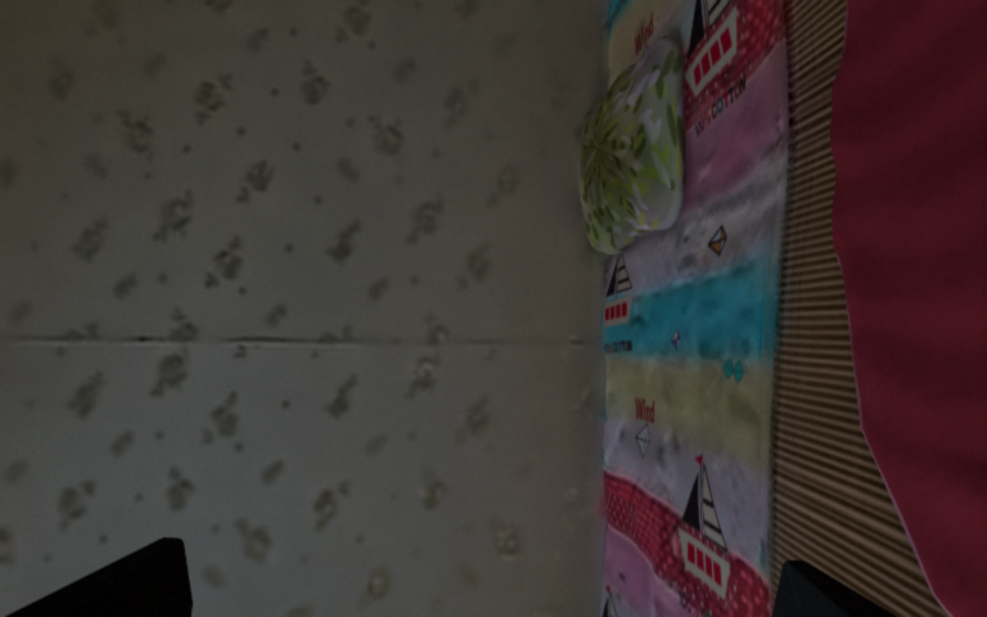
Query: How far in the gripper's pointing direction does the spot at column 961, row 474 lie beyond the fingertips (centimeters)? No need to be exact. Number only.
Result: 25
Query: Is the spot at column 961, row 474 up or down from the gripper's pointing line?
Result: down
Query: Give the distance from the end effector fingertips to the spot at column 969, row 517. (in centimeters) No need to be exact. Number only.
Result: 39
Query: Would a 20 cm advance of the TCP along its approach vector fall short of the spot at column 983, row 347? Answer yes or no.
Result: yes
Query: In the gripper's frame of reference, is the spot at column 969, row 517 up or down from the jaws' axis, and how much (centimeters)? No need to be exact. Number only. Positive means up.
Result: -17
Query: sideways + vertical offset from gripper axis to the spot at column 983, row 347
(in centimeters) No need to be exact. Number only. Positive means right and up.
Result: 26, -8
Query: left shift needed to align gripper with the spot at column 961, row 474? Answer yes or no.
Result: no
